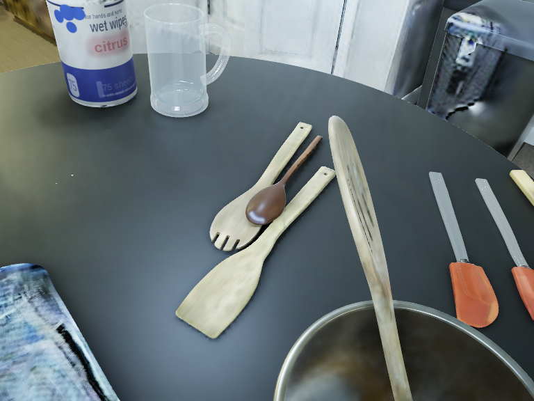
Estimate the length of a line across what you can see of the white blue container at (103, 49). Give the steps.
Actual size ≈ 10.7 cm
Opposite edges: (59, 55), (132, 46)
Size in pixels = √((132 − 59)² + (55 − 46)²) = 74 px
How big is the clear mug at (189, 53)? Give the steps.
Actual size ≈ 16.7 cm
Opposite edges: (185, 4), (194, 114)
Size in pixels = √((194 − 185)² + (114 − 4)²) = 110 px
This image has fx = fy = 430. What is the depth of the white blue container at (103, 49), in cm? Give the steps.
Depth = focal length × actual size ÷ size in pixels = 430 × 10.7 ÷ 74 = 62.2 cm
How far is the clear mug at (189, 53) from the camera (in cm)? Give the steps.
Depth = focal length × actual size ÷ size in pixels = 430 × 16.7 ÷ 110 = 65.3 cm
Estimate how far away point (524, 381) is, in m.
0.224
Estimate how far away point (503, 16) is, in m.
1.454
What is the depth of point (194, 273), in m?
0.458
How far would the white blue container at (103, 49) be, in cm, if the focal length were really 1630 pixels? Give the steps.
Depth = focal length × actual size ÷ size in pixels = 1630 × 10.7 ÷ 74 = 235.7 cm
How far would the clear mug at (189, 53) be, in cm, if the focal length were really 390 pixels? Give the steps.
Depth = focal length × actual size ÷ size in pixels = 390 × 16.7 ÷ 110 = 59.2 cm
